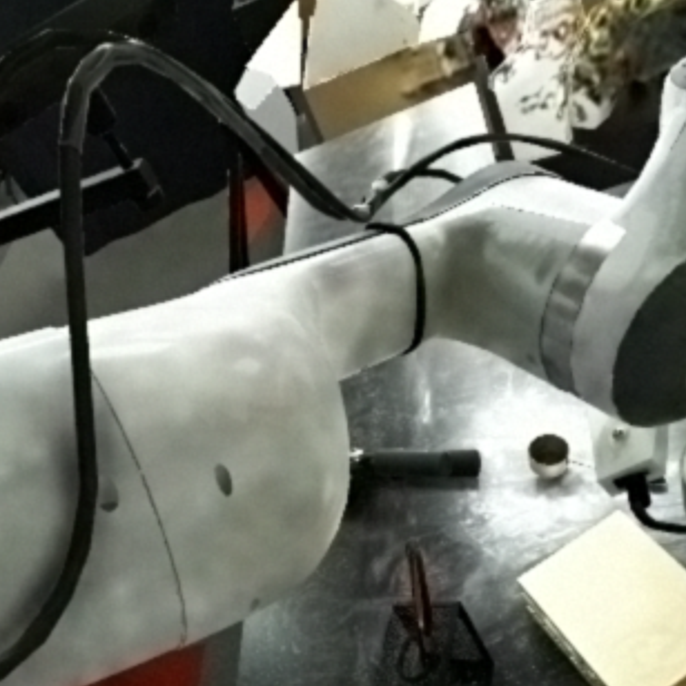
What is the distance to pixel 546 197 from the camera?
0.395 metres

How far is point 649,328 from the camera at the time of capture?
0.325 meters

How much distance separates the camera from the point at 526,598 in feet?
2.097

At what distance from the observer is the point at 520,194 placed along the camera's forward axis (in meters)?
0.405

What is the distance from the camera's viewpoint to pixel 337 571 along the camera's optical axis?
2.607 ft

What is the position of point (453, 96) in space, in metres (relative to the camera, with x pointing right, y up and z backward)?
(0.219, 0.441, -1.577)

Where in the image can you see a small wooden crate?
[589, 598]

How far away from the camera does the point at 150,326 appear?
0.243 m

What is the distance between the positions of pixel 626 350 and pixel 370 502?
56.1 cm

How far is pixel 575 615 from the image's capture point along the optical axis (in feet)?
1.912

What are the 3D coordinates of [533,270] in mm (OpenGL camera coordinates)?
(91, 31, -372)

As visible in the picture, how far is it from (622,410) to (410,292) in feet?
0.385

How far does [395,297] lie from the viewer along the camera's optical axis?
385 mm
